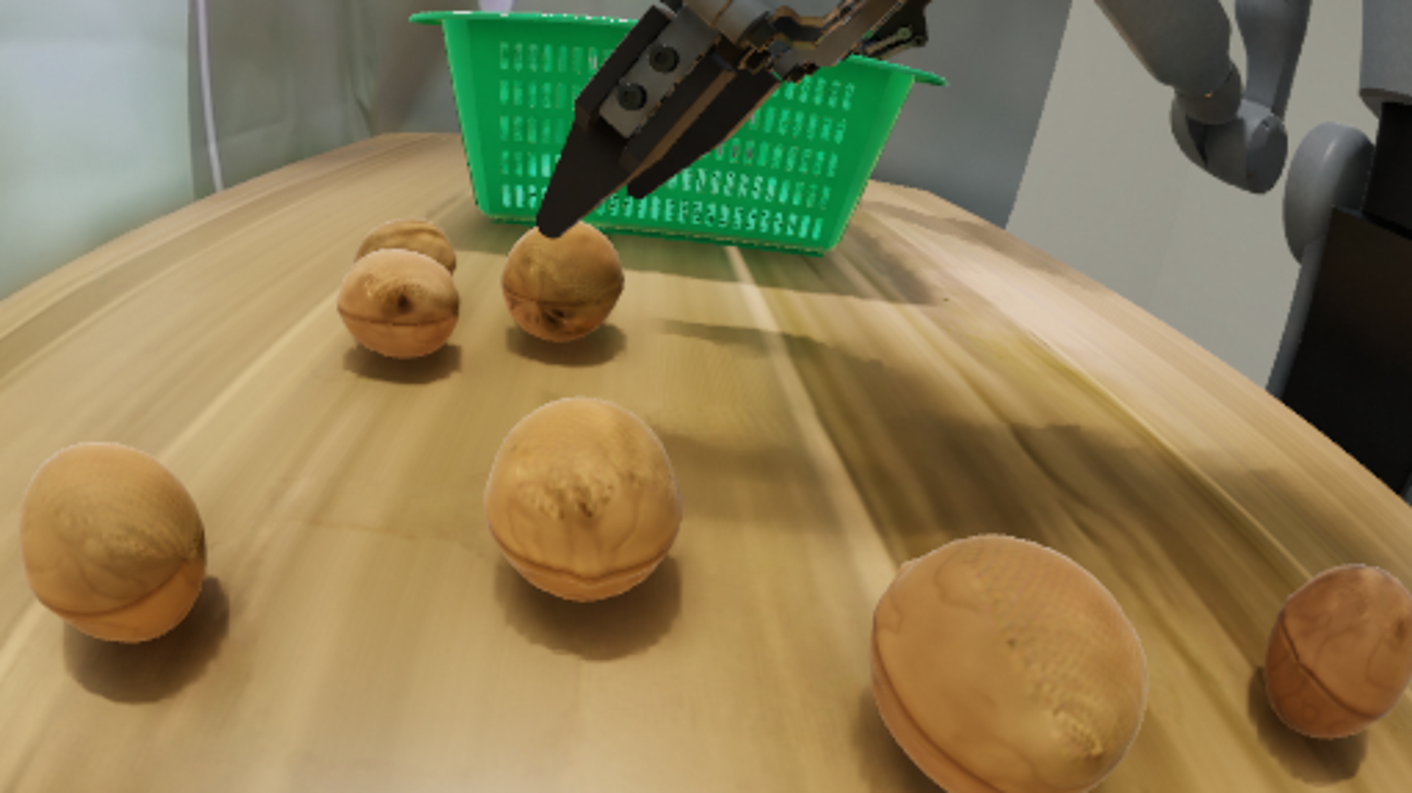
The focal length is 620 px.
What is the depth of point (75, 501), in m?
0.05
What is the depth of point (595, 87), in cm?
11.7
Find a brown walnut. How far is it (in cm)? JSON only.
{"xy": [567, 515], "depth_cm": 8.2}
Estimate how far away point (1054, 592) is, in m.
0.06
